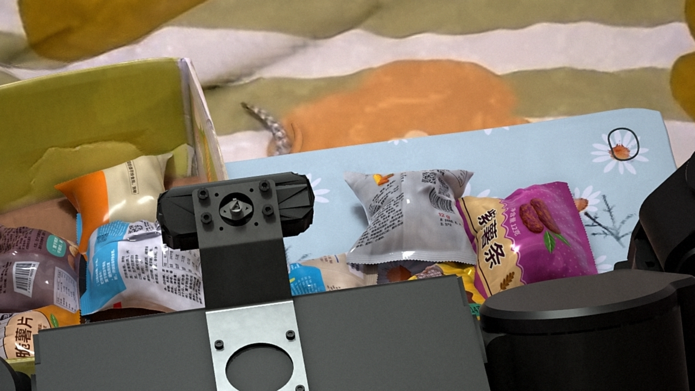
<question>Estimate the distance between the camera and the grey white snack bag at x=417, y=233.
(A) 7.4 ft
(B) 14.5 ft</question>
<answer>A</answer>
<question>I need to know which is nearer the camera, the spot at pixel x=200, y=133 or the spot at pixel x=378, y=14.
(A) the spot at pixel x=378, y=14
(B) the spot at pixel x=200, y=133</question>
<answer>B</answer>
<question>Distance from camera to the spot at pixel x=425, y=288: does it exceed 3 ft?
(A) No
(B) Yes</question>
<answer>B</answer>
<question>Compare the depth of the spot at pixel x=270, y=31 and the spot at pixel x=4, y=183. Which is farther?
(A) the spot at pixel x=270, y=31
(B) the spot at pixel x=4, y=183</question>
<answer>A</answer>
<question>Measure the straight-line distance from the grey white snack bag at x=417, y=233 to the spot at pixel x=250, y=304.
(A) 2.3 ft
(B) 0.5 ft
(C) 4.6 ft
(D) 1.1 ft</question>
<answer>A</answer>
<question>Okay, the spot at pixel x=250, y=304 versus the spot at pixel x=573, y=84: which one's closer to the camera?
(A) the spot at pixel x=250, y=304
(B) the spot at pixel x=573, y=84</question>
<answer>A</answer>
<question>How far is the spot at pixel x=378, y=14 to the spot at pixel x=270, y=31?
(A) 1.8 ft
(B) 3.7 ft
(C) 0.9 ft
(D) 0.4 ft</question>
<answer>D</answer>
